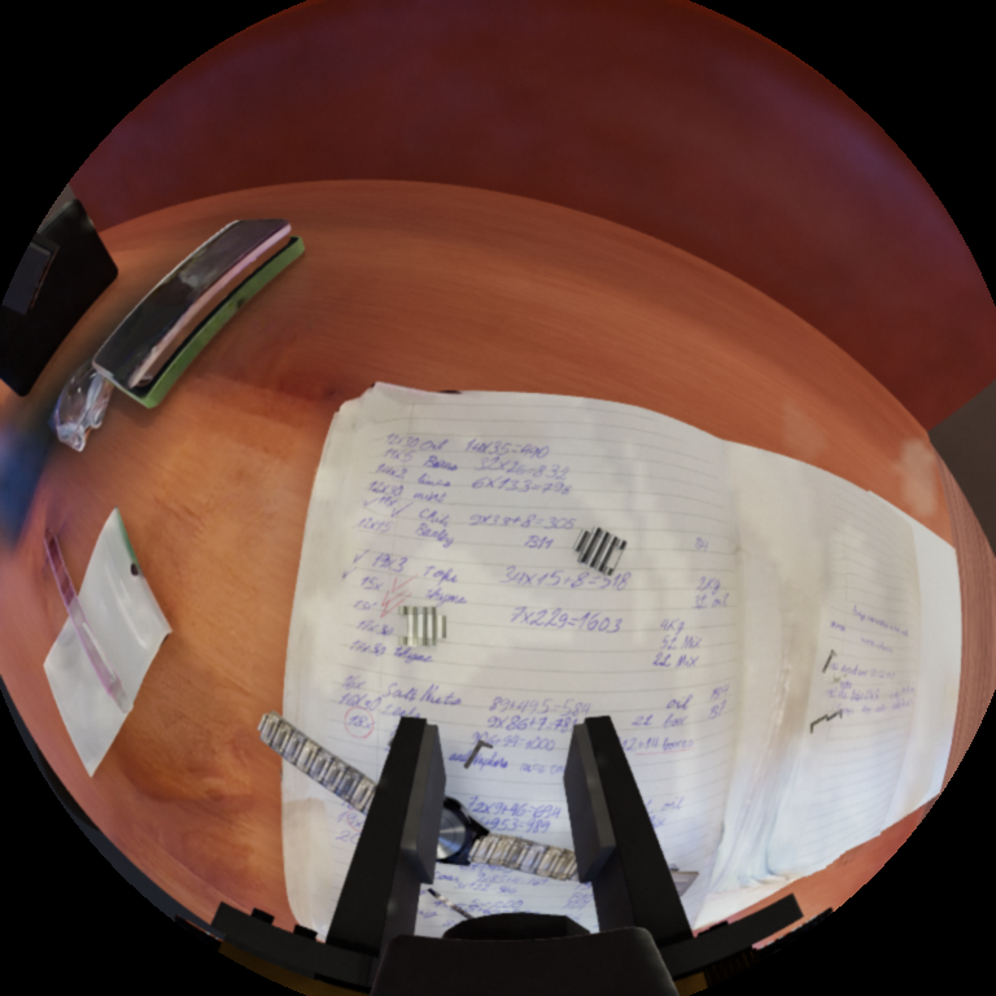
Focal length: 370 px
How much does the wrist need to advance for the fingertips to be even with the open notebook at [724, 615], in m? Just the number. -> 0.039
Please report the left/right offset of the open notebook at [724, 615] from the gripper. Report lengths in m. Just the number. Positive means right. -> 0.084
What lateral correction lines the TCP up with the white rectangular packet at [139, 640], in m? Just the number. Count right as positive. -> -0.160
